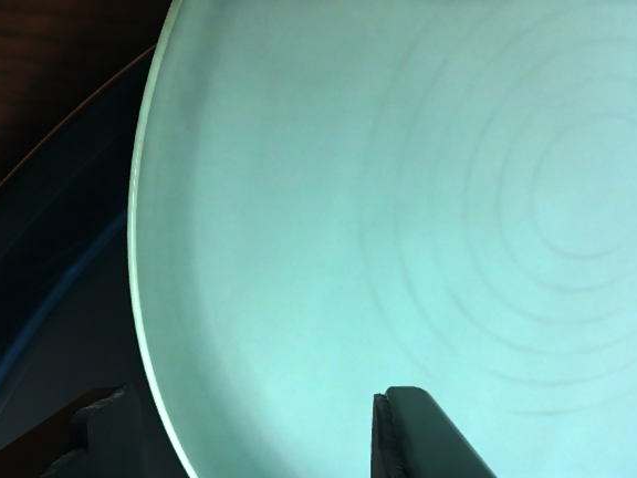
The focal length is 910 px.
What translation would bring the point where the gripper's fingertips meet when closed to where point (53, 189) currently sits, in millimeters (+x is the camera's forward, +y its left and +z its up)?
(65, 37, 26)

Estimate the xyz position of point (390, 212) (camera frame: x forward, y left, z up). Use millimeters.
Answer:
(165, -13, 5)

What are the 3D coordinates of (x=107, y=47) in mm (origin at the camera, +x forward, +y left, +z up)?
(166, 38, 35)

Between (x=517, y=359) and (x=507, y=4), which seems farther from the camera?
(x=517, y=359)

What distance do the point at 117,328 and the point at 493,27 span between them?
0.09m

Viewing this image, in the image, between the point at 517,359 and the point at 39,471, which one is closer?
the point at 39,471

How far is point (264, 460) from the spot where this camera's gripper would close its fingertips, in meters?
0.09

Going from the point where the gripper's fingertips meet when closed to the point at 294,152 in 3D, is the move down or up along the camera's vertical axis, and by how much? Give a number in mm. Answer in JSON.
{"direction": "up", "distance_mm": 33}

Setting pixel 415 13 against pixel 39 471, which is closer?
pixel 39 471

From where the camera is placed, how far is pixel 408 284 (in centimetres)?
17.1

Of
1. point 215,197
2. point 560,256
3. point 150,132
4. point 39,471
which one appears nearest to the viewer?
point 39,471

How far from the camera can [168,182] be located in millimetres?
145

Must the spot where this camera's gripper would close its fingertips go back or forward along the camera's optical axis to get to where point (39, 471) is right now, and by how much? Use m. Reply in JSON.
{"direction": "back", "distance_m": 0.024}

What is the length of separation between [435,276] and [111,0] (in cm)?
7.8

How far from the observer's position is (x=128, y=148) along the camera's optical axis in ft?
0.49

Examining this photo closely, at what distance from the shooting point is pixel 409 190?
165 millimetres

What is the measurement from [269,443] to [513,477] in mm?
57

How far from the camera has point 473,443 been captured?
0.19 meters

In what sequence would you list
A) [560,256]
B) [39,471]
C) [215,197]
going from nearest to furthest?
[39,471], [215,197], [560,256]

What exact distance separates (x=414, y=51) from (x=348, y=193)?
0.03 metres

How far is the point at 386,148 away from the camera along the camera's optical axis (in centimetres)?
16.1

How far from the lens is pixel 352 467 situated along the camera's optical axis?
0.18 metres

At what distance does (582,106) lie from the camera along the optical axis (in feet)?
0.56

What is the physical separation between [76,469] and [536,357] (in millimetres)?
142

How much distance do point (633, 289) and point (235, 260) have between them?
85mm

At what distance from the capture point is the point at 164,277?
0.481 ft

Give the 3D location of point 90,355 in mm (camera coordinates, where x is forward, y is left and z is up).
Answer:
(170, 42, -22)
